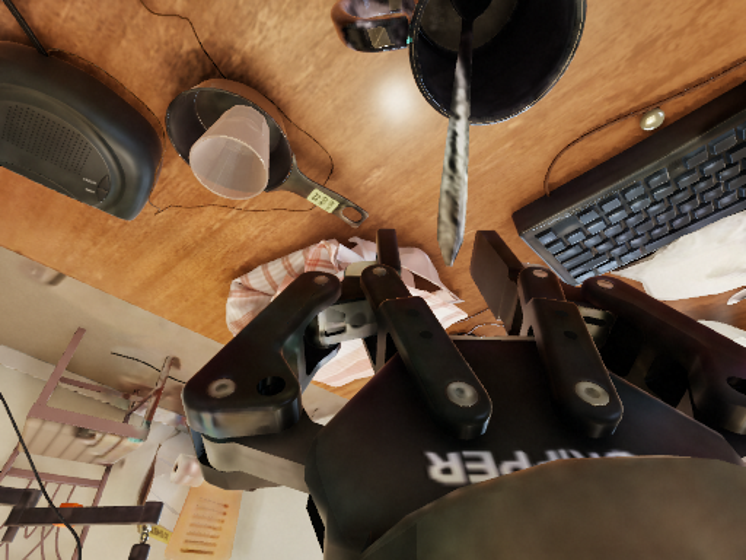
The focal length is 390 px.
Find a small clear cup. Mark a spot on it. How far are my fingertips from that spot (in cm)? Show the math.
Where the fingertips would meet: at (433, 248), depth ≈ 17.2 cm
Small clear cup: at (230, 150), depth ≈ 31.2 cm
Ahead = object depth - fingertip depth = 31.2 - 17.2 = 14.0 cm
Right of the fingertips ≈ -14.0 cm
Down from the fingertips ≈ -8.9 cm
Total distance = √(ahead² + right² + down²) = √(14.0² + (-14.0)² + (-8.9)²) = 21.7 cm
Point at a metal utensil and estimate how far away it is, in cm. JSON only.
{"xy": [459, 158], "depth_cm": 21.4}
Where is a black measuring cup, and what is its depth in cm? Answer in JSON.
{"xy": [195, 120], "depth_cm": 30.8}
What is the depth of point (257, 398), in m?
0.078
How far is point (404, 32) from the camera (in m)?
0.198
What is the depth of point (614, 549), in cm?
3.5
